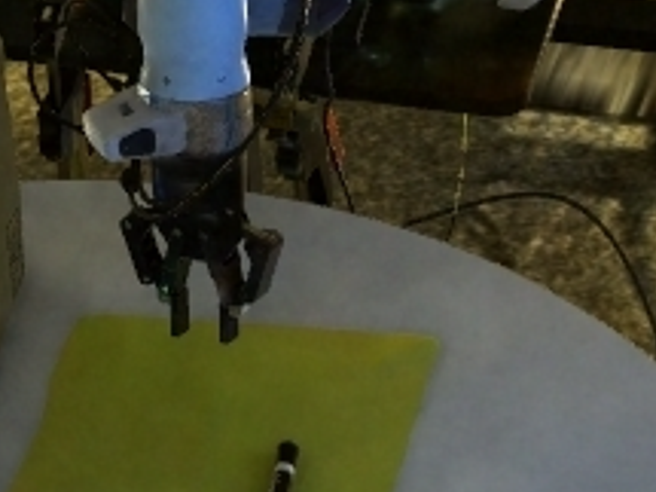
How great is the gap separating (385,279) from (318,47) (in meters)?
0.244

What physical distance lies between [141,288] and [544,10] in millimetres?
446

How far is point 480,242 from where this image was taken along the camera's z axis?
592.6cm

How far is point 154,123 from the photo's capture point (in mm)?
4367

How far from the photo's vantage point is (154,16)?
4.344 metres

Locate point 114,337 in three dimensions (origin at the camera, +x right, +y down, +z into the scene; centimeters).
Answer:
(-18.2, 7.8, 475.2)

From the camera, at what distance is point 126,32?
4.945 metres

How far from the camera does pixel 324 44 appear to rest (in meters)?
4.869

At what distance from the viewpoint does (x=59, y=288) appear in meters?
4.810

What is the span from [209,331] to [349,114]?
138.0cm

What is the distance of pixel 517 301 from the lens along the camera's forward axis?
4757mm

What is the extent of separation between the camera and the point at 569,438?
462.0 cm

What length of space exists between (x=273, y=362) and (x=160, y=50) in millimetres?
447

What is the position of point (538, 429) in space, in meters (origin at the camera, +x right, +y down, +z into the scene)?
(0.175, 0.152, 4.632)

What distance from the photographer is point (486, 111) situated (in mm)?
4849

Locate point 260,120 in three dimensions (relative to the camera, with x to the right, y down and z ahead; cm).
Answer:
(-5.2, -9.7, 430.5)
